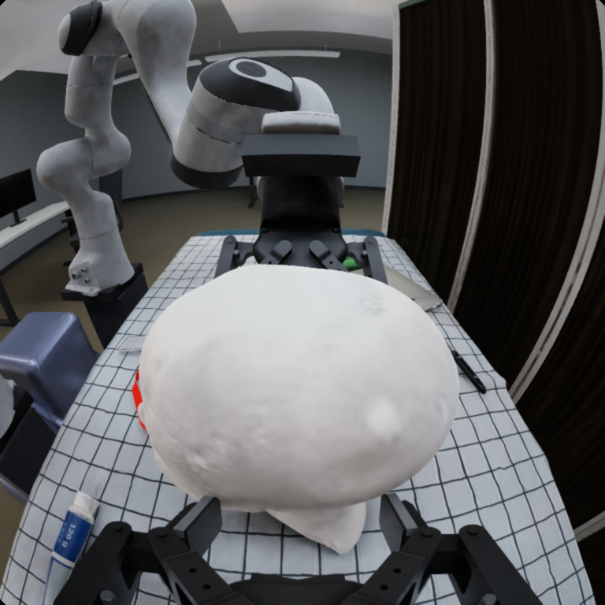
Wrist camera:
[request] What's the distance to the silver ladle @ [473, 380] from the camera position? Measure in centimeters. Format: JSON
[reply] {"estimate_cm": 40.4}
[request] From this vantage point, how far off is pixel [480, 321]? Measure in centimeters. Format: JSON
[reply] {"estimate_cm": 86.3}
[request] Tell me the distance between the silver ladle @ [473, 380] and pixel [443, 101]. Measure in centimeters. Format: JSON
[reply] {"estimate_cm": 95.8}
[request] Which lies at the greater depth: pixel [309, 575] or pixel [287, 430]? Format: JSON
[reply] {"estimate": "pixel [309, 575]"}
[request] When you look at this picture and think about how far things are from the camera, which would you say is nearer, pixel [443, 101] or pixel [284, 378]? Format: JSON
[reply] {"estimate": "pixel [284, 378]"}
